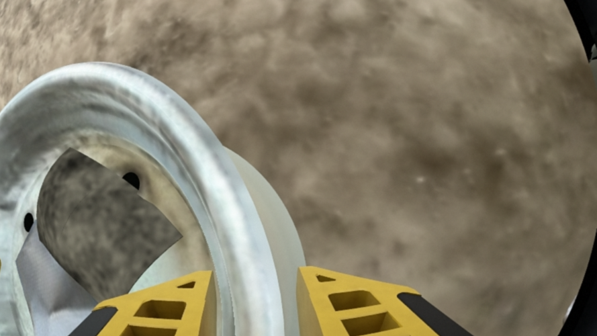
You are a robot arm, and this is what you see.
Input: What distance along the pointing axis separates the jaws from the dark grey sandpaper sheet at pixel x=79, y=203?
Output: 3.5 centimeters from the fingertips.
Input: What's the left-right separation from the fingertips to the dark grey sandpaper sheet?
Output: 7.5 centimeters to the left or so.
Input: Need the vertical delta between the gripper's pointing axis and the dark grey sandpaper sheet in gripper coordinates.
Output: 0.4 centimeters up in the wrist view.
